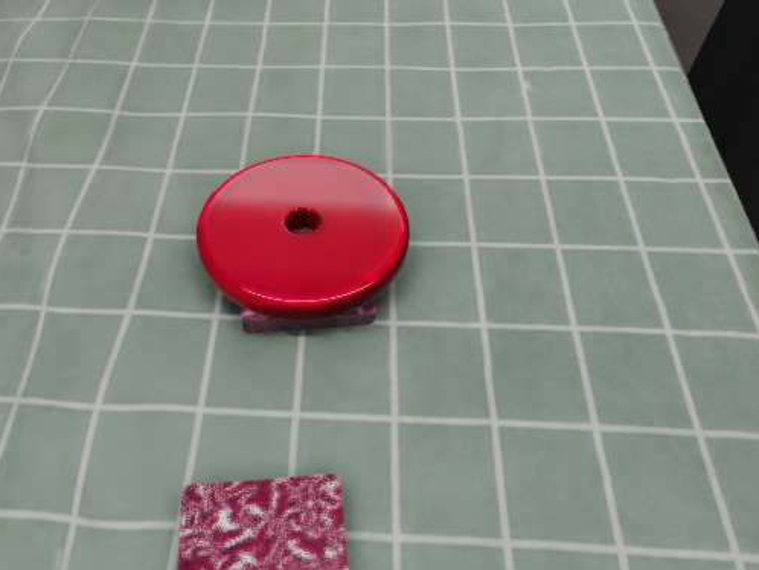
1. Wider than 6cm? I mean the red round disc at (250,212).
yes
